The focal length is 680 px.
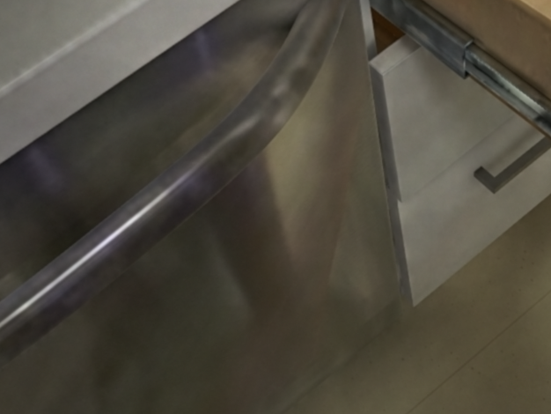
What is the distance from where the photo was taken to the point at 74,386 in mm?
564

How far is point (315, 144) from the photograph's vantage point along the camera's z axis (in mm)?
524

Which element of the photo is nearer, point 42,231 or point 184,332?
point 42,231

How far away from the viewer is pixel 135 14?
32.6cm

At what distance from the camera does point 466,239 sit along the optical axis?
0.941 meters

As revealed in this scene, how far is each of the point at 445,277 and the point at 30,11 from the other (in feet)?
2.592

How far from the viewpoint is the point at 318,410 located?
1.073 metres

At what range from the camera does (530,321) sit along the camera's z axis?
105.9cm

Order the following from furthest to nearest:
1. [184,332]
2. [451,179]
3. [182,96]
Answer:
1. [451,179]
2. [184,332]
3. [182,96]

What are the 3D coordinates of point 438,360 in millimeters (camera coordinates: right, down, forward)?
(253, 236, 1064)

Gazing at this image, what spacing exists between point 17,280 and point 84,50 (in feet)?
0.564

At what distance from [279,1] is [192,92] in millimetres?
74

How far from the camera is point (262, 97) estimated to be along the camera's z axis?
1.226 ft

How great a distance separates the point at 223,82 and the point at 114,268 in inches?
5.05

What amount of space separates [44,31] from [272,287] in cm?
39.0

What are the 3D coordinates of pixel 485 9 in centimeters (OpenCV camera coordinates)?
(12.6, -11.9, 39.7)

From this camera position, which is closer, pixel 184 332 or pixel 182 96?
pixel 182 96

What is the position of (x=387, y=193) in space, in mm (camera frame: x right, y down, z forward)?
(120, -15, 725)

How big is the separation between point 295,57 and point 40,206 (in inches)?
6.64

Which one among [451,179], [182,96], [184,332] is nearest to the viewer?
[182,96]

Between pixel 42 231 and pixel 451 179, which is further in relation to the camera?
pixel 451 179

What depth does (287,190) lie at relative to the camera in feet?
1.798

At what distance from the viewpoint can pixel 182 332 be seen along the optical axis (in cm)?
61.4
